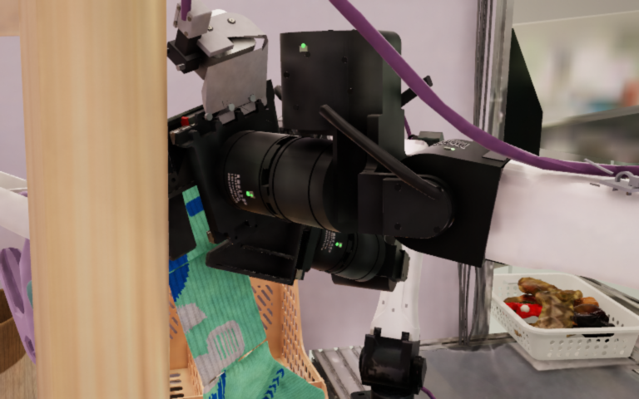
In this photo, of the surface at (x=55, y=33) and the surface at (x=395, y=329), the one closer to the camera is the surface at (x=55, y=33).
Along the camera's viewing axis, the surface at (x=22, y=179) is 0.333 m out.
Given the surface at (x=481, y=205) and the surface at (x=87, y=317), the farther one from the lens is the surface at (x=481, y=205).
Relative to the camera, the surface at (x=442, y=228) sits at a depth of 0.372 m.
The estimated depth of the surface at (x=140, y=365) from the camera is 0.229 m.
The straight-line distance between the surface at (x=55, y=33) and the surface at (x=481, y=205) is 0.246 m.
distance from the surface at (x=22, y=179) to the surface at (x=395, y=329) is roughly 0.689 m
